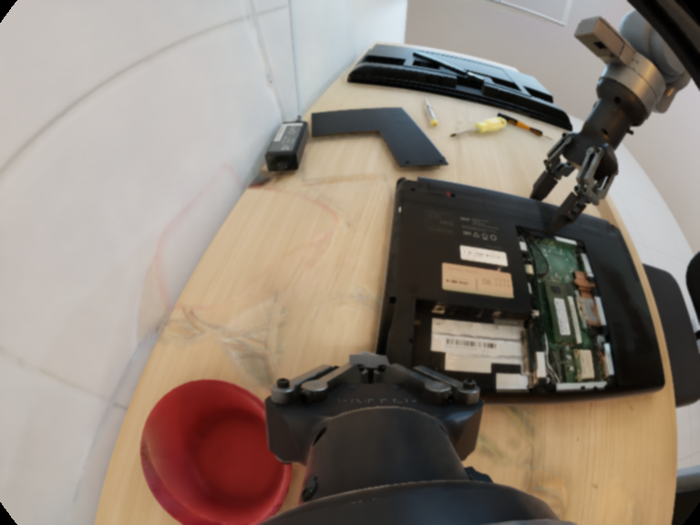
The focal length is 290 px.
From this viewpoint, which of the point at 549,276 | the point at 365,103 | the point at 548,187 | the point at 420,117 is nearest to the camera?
the point at 549,276

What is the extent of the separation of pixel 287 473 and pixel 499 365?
0.18 meters

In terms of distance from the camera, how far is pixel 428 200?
0.30 metres

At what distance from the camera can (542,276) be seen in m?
0.25

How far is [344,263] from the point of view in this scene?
28.3 cm

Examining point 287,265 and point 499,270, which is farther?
point 287,265

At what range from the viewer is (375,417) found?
2.98 inches

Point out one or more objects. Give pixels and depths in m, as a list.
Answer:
- yellow screwdriver (489, 122): 0.453 m
- black monitor (398, 66): 0.566 m
- black power adapter (290, 152): 0.355 m

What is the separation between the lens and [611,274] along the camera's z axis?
9.48 inches

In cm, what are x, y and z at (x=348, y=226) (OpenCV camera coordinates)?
(-0.1, -3.9, 31.3)

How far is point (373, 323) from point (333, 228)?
0.12 metres

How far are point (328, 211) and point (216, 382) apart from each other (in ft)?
0.73

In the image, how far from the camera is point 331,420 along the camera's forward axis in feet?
0.28

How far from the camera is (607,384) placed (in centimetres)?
17.8

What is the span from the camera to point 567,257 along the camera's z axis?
10.63 inches

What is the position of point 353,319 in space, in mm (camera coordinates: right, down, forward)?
(3, 49, 248)

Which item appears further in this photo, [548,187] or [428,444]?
[548,187]

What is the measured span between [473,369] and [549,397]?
7.1 centimetres
